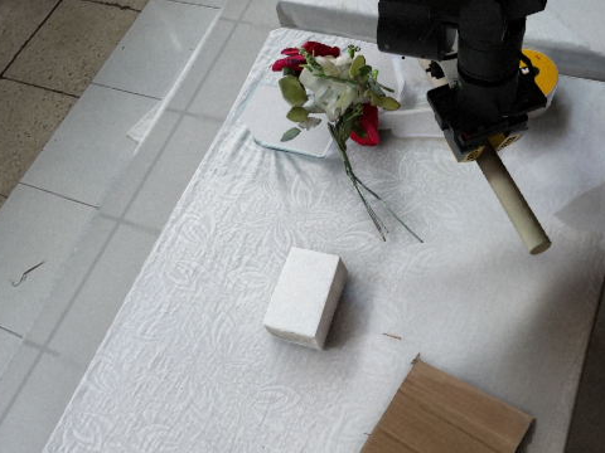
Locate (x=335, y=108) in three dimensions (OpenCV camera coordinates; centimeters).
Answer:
(4.1, -14.4, 78.6)

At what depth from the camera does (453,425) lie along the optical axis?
0.629m

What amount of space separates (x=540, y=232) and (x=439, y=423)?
216 mm

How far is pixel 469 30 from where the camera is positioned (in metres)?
0.526

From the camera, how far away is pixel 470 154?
68.1cm

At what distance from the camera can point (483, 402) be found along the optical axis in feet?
2.093

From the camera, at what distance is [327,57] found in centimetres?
79.4

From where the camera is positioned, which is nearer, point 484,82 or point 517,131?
point 484,82

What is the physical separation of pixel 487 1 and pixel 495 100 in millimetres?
135

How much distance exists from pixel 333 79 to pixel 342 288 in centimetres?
24.4

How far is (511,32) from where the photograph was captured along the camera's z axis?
21.49 inches

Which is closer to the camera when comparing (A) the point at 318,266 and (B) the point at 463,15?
(B) the point at 463,15

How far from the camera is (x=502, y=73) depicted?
578mm

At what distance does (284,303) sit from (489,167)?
0.267 meters

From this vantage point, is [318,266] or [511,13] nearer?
[511,13]

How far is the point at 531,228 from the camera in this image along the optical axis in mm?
647

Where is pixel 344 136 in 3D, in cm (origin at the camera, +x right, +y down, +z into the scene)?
(5.2, -11.2, 79.5)

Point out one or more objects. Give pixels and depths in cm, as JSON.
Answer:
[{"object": "beige roll", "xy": [531, 225], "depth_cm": 64.8}, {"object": "white block", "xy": [304, 313], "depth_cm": 68.8}]
